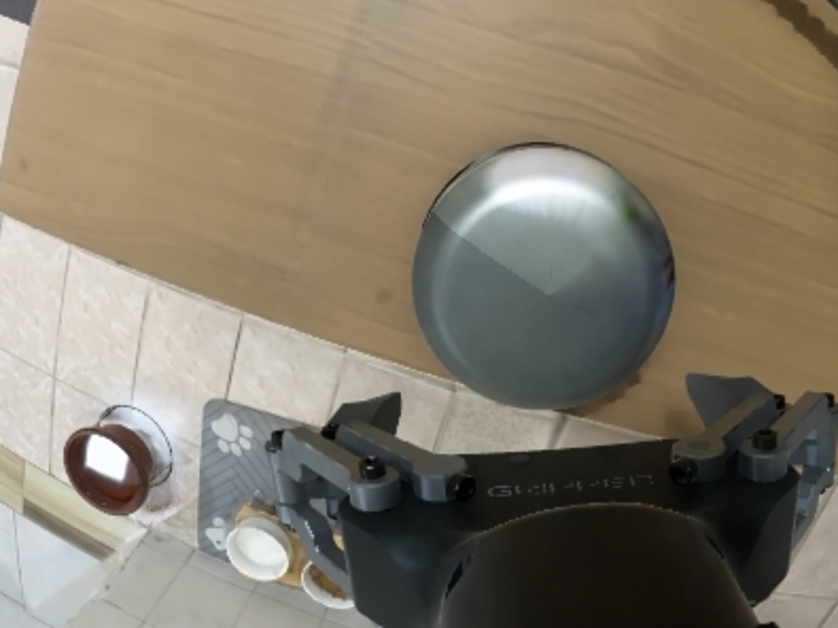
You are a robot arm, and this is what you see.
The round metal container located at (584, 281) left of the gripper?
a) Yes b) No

b

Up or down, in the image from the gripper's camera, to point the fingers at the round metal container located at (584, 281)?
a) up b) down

a

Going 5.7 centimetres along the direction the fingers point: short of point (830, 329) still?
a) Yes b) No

a

